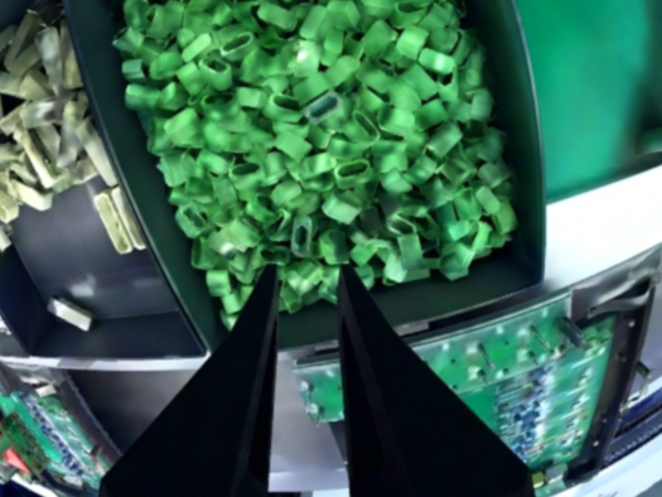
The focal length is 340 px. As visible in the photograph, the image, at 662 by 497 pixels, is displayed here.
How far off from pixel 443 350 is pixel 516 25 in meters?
0.157

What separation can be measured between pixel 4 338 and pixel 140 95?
282mm

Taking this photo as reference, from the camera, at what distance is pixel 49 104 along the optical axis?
115 mm

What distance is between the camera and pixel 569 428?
24.4cm

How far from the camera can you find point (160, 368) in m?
0.217

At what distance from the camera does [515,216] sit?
0.143 m

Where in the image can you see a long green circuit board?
(30, 452)

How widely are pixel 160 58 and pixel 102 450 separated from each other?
384 mm

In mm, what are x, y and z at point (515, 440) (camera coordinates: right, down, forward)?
(166, 176, 248)

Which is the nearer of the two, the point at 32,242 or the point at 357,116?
the point at 357,116

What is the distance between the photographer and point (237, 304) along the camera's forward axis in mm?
160

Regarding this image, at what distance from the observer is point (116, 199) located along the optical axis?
0.151 metres

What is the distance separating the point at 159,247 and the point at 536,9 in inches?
8.42

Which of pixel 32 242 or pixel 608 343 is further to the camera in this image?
pixel 608 343

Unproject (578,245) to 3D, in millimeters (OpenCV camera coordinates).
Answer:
(153, 3, 176)

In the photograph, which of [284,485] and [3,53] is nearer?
[3,53]

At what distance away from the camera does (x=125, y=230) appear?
161mm

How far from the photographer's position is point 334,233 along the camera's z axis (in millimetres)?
151

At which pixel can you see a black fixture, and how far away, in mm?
[631,283], 183 mm
